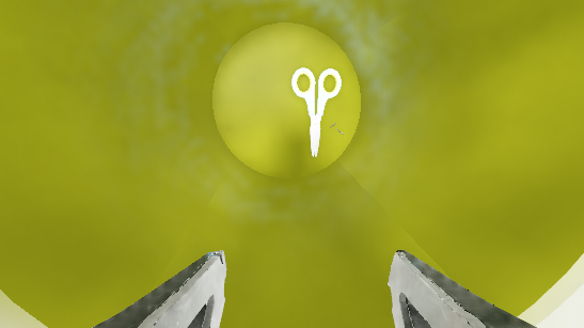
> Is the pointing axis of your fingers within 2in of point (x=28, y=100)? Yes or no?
no
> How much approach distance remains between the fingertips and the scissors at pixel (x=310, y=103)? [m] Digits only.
0.301
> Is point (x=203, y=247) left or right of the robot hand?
left
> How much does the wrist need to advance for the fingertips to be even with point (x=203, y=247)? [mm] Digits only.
88
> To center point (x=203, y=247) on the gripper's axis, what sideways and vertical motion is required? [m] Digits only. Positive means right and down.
(-0.080, 0.071)
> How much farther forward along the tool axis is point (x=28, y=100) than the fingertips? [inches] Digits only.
2.0
